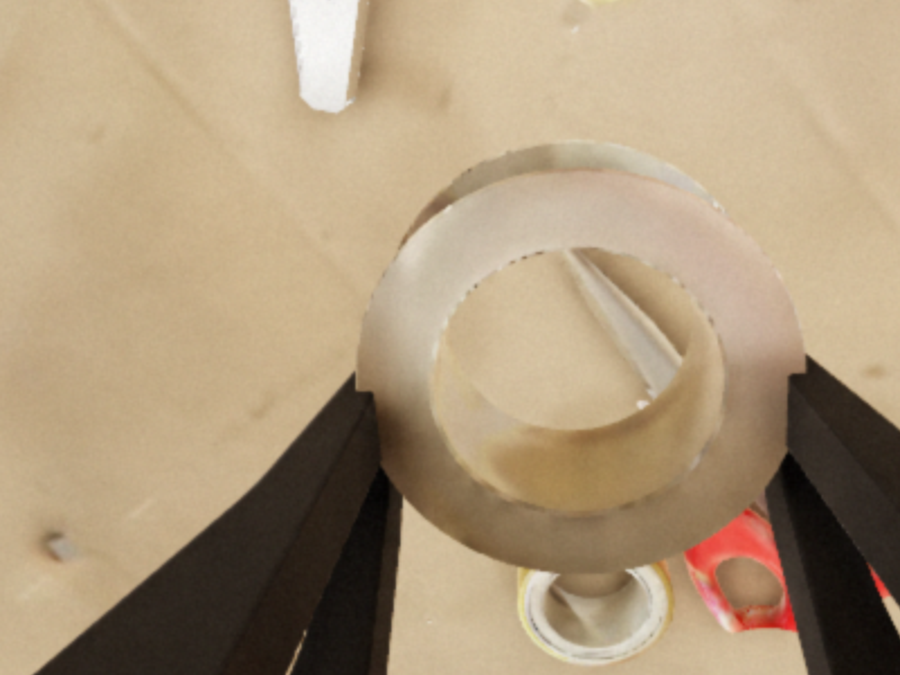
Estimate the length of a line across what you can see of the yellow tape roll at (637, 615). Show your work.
Actual span ≈ 5.1 cm
Edges: (520, 618), (674, 611)
Span in the image = sqrt((674 - 520)^2 + (618 - 611)^2) = 154 px
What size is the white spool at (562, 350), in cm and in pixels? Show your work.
Actual span ≈ 5.5 cm
Edges: (421, 209), (733, 521)
Span in the image = sqrt((733 - 421)^2 + (521 - 209)^2) = 441 px
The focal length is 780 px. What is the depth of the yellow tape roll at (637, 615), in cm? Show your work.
Depth = focal length * actual span / span in the image = 780 * 5.1 / 154 = 25.8 cm
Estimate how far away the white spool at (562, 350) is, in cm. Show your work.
Depth = focal length * actual span / span in the image = 780 * 5.5 / 441 = 9.7 cm
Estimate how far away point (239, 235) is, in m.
0.253
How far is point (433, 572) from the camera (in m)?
0.286
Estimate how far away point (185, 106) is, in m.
0.242
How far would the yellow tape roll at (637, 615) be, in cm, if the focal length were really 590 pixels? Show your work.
Depth = focal length * actual span / span in the image = 590 * 5.1 / 154 = 19.5 cm
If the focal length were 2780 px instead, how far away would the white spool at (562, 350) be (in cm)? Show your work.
Depth = focal length * actual span / span in the image = 2780 * 5.5 / 441 = 34.7 cm
